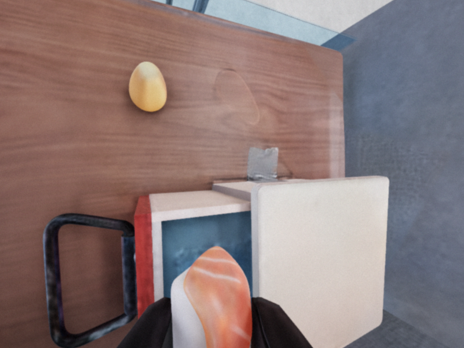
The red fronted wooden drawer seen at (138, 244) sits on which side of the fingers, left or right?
left
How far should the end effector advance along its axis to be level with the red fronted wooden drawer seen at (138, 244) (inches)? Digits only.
0.7
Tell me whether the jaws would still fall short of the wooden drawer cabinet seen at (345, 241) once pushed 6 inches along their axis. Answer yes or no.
No
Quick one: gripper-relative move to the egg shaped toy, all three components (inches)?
1.9 left; 5.5 up; 2.3 forward
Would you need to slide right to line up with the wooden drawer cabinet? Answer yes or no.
Yes
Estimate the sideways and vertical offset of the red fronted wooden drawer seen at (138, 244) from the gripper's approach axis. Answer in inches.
1.6 left; 1.1 up
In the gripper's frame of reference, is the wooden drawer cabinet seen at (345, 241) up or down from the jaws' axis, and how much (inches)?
0.6 up
